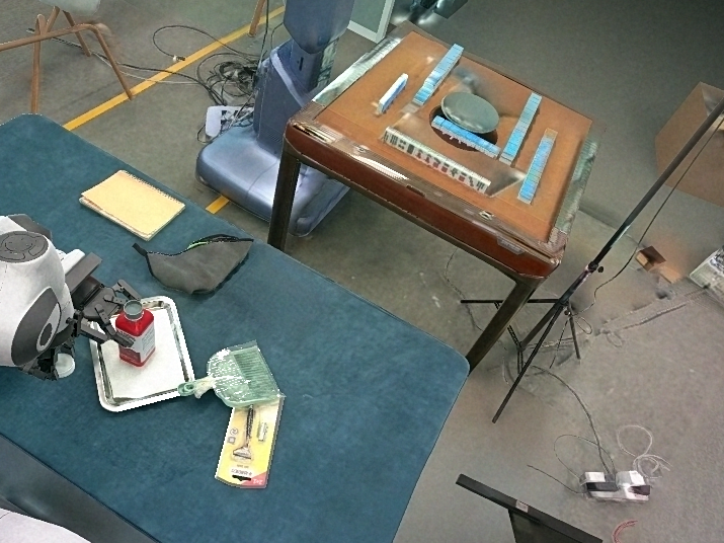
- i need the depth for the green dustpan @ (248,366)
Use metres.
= 1.26
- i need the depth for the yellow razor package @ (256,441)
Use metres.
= 1.18
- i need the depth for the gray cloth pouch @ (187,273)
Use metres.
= 1.35
